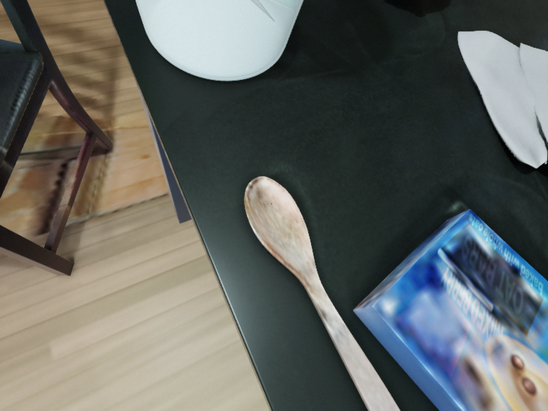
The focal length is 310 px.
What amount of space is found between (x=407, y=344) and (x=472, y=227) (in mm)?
130

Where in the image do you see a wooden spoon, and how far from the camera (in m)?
[270,221], 0.271 m

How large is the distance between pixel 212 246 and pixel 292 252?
69 millimetres

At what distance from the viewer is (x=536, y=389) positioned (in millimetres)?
229

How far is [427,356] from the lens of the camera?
8.76 inches

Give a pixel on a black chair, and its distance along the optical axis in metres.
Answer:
(28, 75), 0.634 metres

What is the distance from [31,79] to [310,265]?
0.724 m

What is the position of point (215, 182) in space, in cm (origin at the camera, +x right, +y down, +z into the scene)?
(-5.4, -2.2, 28.5)

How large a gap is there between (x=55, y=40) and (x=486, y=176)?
1.557 metres

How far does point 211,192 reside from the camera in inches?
11.03

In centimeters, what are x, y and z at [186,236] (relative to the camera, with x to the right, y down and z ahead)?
(-29.1, 10.3, 101.8)

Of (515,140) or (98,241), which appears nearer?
(515,140)

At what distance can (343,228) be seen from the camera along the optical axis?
0.291m

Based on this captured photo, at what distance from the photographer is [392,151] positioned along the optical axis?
1.112ft

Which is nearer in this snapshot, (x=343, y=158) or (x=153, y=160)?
(x=343, y=158)

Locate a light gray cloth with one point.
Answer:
[484,54]

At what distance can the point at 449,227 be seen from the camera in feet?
0.907

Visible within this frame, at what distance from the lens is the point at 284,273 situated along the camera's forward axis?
0.263 m

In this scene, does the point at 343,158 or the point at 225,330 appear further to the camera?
the point at 225,330

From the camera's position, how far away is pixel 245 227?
273 mm
